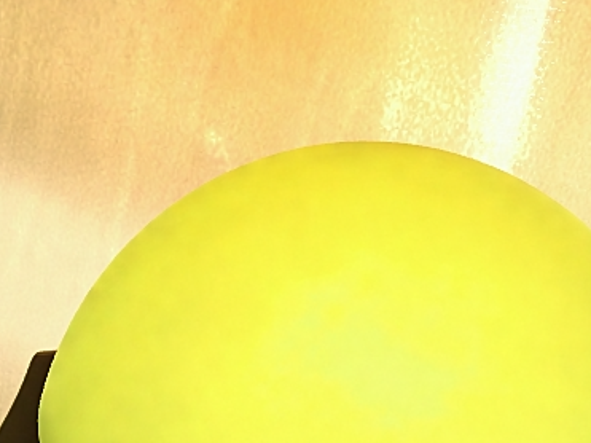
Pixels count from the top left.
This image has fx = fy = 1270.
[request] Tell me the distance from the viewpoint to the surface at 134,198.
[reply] ~0.194 m
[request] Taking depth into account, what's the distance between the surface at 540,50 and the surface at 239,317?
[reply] ~0.100 m
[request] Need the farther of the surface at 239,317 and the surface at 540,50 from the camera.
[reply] The surface at 540,50
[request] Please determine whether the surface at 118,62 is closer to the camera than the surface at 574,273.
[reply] No
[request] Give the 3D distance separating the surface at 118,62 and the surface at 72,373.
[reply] ~0.089 m
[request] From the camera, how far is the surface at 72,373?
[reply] ~0.103 m
